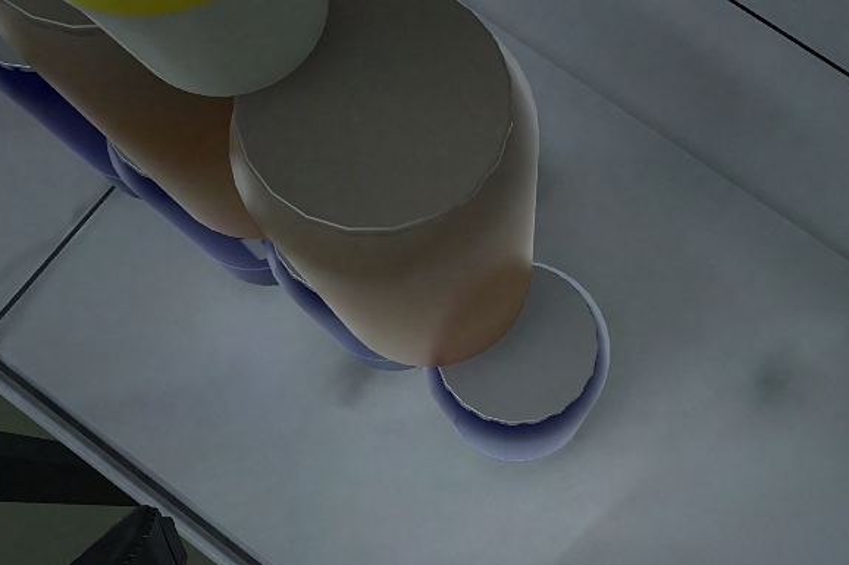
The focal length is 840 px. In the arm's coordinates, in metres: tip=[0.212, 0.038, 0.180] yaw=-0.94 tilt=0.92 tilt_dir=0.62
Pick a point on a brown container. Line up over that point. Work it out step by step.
Brown container: pixel (370, 201)
Spot straight below the gripper: (523, 523)
Error right in the image ≈ -0.030 m
Error up in the image ≈ 0.060 m
Image right, in the arm's axes = (cos(yaw), sin(yaw)) = (cos(-0.94), sin(-0.94)) = (0.590, -0.808)
Image up, in the arm's axes = (-sin(yaw), cos(yaw)) = (0.808, 0.590)
Move = error right · image right + error up · image up = -0.030 · (0.590, -0.808) + 0.060 · (0.808, 0.590) = (0.031, 0.060) m
New position = tip + move = (0.212, 0.038) + (0.031, 0.060) = (0.243, 0.098) m
Length of the move = √(0.031² + 0.060²) = 0.068 m
Lined up before the move (within 0.02 m)? 0.068 ≥ 0.02, so no
